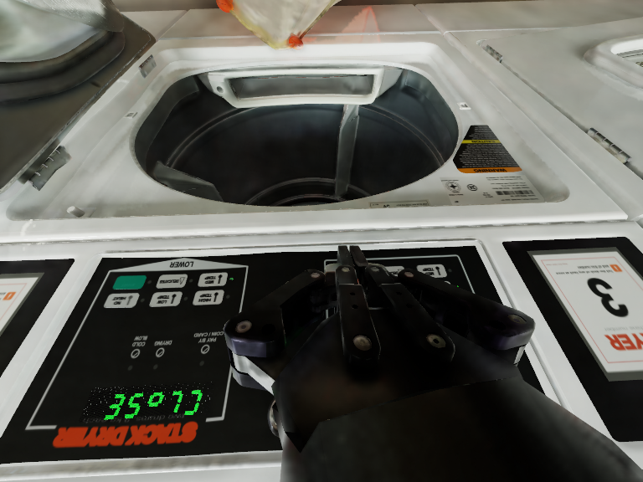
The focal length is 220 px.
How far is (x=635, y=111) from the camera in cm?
29.8

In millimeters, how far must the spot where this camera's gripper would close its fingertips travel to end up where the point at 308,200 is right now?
903

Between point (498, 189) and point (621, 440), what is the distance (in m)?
0.23

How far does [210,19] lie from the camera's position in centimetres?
58.7

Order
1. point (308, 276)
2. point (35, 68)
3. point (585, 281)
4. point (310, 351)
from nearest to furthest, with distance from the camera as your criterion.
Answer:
point (310, 351), point (308, 276), point (585, 281), point (35, 68)

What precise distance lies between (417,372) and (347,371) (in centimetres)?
2.3

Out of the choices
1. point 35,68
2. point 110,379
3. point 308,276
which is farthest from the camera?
point 35,68

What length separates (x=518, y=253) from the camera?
0.19 meters

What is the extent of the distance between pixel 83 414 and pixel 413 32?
0.81 m

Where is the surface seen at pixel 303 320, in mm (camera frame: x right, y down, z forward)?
(-10, 43, 119)

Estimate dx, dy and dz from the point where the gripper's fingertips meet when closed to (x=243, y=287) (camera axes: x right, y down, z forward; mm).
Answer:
(-84, 25, 5)

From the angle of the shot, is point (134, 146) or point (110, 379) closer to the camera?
point (110, 379)

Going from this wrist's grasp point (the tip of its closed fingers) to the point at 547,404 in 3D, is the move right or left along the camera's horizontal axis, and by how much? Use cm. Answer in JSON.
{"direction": "right", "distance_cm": 2.1}

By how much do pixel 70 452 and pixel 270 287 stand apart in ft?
0.47

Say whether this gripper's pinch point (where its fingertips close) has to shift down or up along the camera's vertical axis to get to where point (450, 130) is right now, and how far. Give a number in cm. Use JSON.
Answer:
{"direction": "up", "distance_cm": 20.8}

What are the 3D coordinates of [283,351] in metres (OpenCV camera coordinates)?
(-0.015, 0.043, 0.084)

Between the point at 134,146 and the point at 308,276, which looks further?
the point at 134,146

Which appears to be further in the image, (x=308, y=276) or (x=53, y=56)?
(x=53, y=56)

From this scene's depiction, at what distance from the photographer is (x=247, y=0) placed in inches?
17.91

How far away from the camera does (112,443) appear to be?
5.05 inches

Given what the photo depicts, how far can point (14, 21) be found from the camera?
0.30m

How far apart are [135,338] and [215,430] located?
0.09 meters

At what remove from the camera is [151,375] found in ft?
0.48

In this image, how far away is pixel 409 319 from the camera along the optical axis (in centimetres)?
8.3

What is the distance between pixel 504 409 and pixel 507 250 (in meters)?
0.21

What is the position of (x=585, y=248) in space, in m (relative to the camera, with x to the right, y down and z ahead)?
(0.238, 0.006, 0.196)

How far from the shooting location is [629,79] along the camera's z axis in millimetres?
330
